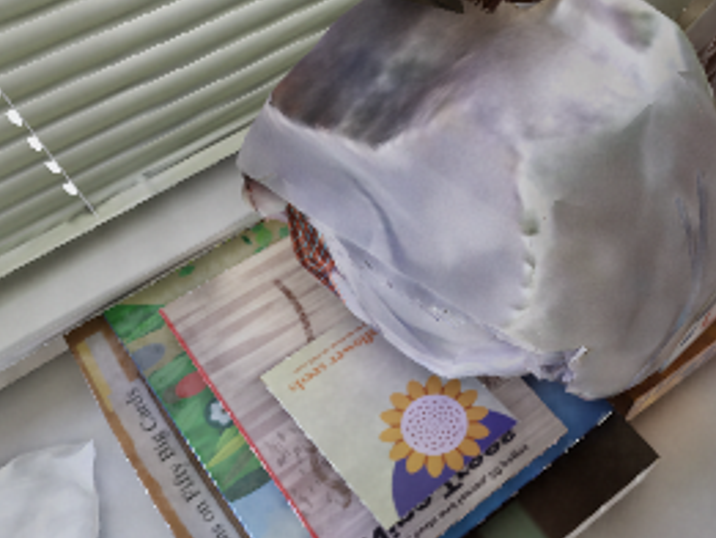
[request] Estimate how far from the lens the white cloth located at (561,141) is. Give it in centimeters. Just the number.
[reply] 25.7
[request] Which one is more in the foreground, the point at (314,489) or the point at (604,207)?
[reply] point at (604,207)
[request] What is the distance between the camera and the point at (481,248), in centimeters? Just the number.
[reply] 28.1
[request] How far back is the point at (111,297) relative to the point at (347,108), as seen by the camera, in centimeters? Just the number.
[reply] 13.8
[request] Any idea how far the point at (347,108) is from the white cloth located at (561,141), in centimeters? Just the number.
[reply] 10.7
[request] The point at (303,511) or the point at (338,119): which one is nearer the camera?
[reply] point at (338,119)
